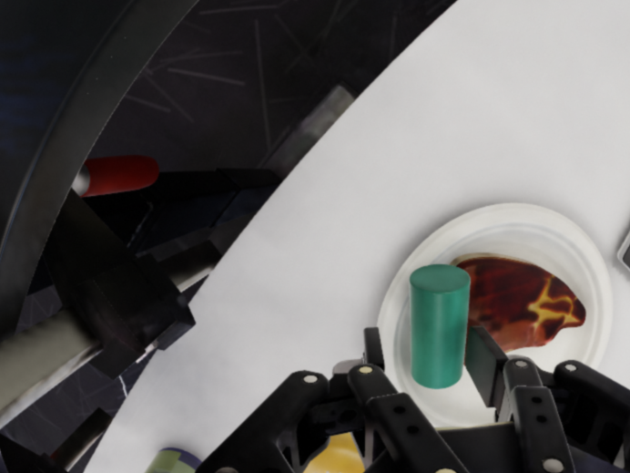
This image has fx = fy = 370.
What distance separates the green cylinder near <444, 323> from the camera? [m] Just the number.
0.160
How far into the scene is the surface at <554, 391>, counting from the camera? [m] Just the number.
0.101
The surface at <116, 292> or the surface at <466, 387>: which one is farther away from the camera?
surface at <466, 387>
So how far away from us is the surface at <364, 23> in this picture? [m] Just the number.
0.859
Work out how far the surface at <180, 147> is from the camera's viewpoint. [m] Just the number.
0.970
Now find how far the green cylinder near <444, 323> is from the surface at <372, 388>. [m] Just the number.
0.070
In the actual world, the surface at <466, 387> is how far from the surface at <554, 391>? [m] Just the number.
0.110
